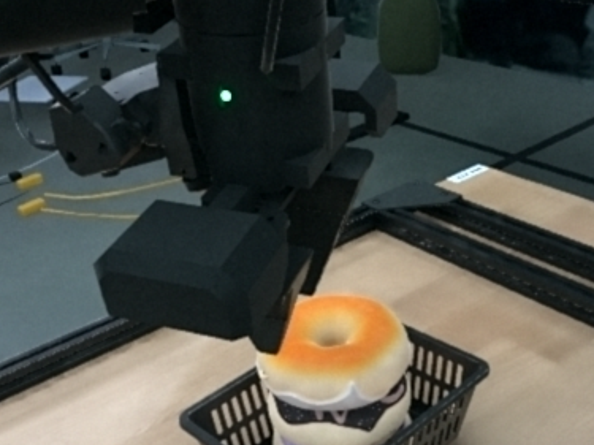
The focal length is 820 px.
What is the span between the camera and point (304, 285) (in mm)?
414

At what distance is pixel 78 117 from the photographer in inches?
12.70

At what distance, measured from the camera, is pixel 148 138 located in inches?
13.16

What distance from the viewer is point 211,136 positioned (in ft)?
1.061

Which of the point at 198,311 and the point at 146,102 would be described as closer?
the point at 198,311

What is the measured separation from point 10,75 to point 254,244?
122 millimetres

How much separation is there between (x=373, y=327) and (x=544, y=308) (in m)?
0.231

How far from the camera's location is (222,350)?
0.606 m

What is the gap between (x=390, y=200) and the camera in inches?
29.95

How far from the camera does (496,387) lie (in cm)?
53.6

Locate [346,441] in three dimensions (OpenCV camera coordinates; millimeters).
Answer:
(26, 116, 427)

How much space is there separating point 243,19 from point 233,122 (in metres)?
0.040

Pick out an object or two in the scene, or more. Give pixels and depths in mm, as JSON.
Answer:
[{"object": "orange-topped donut", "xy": [320, 363], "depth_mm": 416}]

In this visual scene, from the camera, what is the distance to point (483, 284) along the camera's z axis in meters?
0.656

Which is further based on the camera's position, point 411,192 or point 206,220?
point 411,192

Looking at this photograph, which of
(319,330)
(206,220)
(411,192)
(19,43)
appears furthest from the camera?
(411,192)

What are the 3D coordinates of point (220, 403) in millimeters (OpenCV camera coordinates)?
(-44, 105, 473)

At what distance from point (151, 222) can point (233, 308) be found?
4.9 cm
